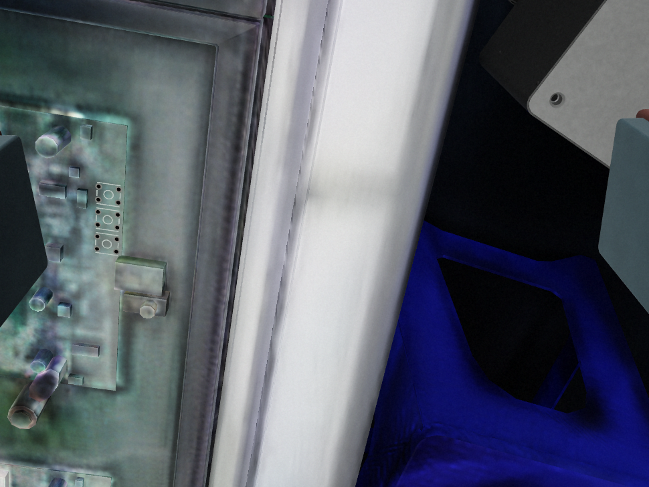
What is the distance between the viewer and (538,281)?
948 millimetres

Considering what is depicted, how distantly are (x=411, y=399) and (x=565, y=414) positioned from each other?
0.563ft

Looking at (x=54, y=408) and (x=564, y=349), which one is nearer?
(x=54, y=408)

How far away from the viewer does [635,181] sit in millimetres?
86

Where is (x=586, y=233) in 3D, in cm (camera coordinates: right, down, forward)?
(39.2, -1.6, 105.2)

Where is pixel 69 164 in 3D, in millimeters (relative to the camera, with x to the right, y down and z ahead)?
(-78, -24, 217)

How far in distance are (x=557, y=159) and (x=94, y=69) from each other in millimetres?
894

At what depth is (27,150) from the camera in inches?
8.47

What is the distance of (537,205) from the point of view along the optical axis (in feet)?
3.38

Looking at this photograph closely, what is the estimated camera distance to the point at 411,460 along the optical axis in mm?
643

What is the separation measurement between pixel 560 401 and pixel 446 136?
51.4cm

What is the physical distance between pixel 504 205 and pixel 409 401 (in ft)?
1.47

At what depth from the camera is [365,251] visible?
0.22m

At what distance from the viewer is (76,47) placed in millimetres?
202

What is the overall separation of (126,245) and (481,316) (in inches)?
37.20

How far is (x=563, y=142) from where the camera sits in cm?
99.1

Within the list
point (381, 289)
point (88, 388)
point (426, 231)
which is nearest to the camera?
point (381, 289)

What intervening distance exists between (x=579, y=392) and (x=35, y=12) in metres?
1.16

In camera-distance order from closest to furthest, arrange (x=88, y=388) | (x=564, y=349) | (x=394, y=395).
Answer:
(x=88, y=388) < (x=394, y=395) < (x=564, y=349)

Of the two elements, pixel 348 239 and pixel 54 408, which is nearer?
pixel 348 239

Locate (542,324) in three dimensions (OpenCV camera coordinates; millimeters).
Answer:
(348, 130, 1121)

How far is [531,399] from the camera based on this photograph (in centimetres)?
118.5

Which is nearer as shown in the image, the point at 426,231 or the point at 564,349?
the point at 426,231
